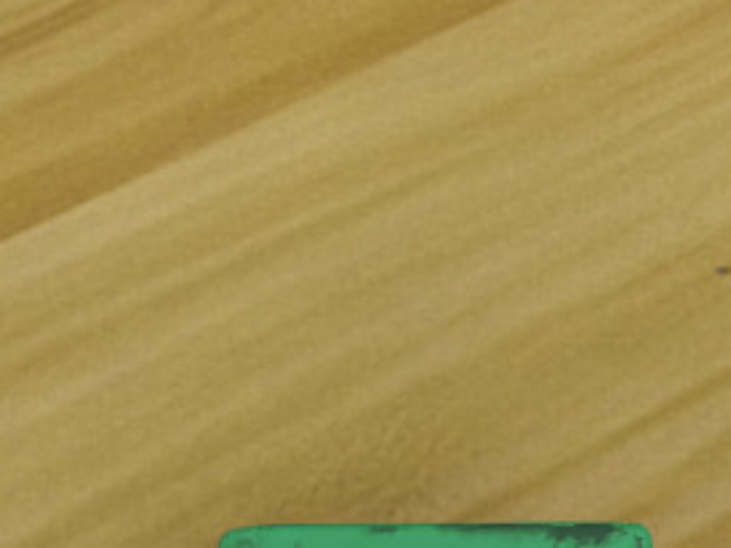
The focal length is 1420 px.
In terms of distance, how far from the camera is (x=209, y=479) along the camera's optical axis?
21.7 cm

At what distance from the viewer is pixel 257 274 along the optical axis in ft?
0.769

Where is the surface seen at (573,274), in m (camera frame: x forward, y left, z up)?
(0.232, -0.034, 0.000)

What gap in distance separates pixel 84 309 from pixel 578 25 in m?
0.101

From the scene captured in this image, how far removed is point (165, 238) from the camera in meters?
0.238

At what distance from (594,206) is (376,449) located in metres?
0.057

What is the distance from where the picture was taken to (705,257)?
232 mm

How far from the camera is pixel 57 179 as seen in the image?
0.803 feet

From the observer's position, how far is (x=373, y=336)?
0.228m

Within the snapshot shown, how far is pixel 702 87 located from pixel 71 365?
0.388 feet

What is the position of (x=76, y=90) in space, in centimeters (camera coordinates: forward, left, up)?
(25.4, 5.1, 3.2)

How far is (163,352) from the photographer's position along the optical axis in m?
0.228

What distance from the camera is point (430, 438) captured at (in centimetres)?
21.9

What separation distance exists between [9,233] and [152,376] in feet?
0.122

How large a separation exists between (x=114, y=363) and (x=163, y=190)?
3.3 centimetres

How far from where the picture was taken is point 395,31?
0.845 ft

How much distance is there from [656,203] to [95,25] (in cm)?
10.5

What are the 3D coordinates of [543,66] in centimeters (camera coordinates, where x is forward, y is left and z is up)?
(25.3, -3.2, 3.7)
